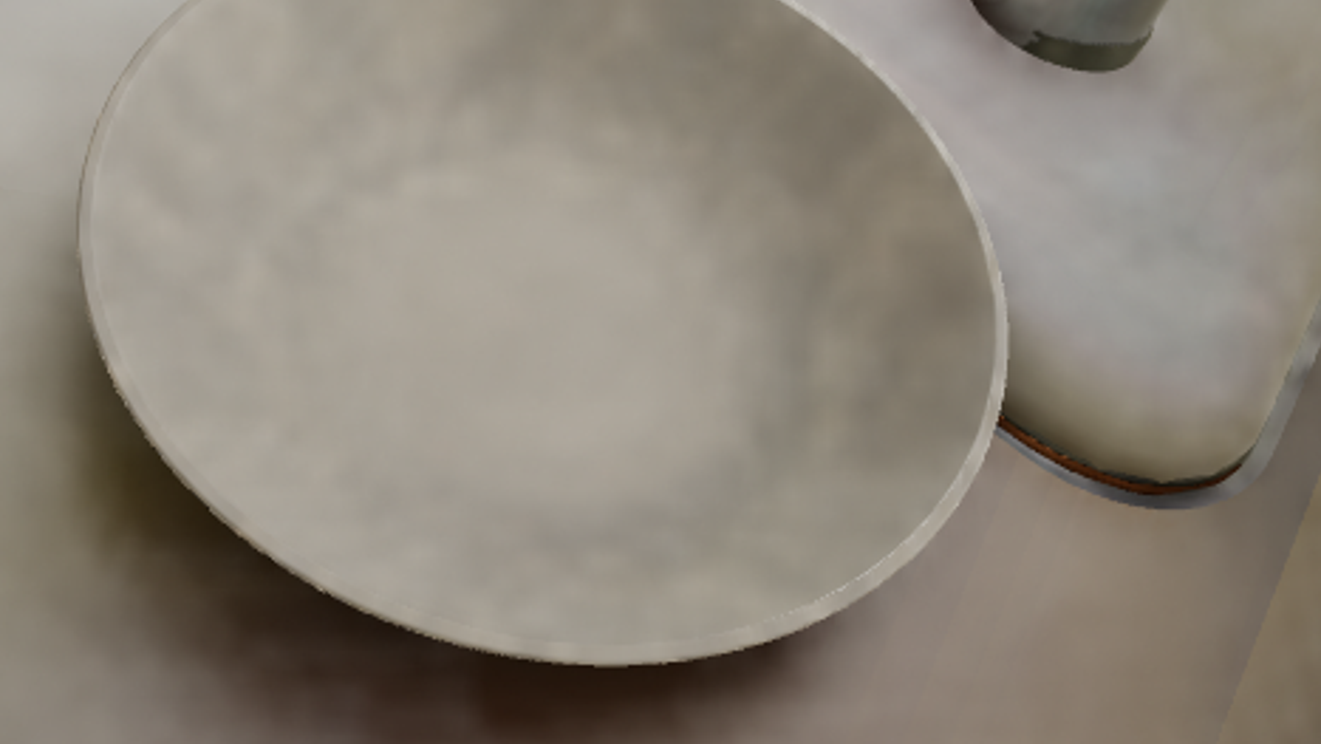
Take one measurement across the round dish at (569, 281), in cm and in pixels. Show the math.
Real size ≈ 13.4 cm
Opposite edges: (90, 135), (992, 436)
Size in pixels = √((992 − 90)² + (436 − 135)²) = 951 px
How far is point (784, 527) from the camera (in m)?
0.159
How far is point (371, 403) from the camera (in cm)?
17.2
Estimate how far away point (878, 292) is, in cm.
18.4
